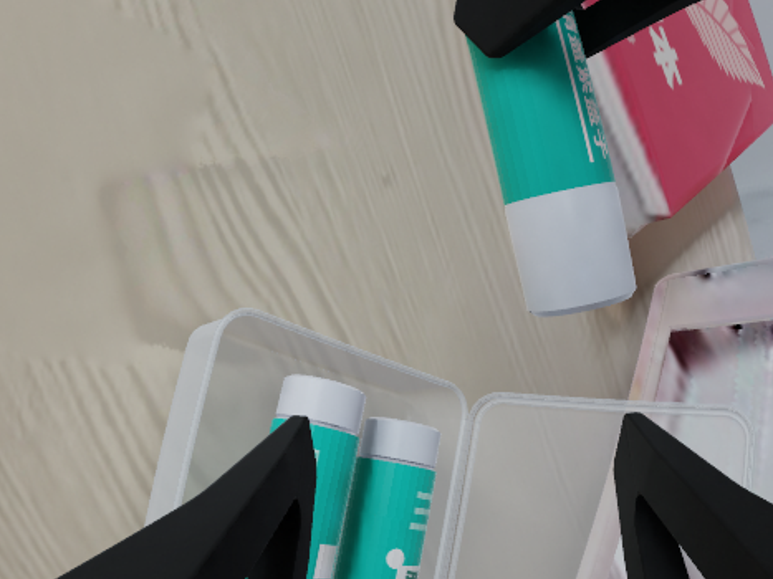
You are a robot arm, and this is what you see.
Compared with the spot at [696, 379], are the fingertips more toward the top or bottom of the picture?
The fingertips are nearer the bottom of the picture than the spot at [696, 379].
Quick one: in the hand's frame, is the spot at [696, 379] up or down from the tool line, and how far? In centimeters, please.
The up/down offset of the spot at [696, 379] from the tool axis, in the gripper frame, is 11.4 centimeters down.
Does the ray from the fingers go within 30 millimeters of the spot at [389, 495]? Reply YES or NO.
NO.
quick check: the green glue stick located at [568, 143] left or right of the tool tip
My answer: right.
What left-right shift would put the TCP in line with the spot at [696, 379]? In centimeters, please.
Probably 12.2 centimeters to the right.
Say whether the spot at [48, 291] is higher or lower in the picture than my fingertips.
The spot at [48, 291] is higher in the picture.
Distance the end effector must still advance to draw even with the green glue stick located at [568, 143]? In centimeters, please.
4.2 centimeters from the fingertips.
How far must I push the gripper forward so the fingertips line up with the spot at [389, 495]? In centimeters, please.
Roughly 4.4 centimeters.
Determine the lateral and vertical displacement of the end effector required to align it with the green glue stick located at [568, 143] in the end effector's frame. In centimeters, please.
Shift 2.1 centimeters to the right and 4.1 centimeters up.
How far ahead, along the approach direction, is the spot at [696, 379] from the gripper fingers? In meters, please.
0.161 meters more.
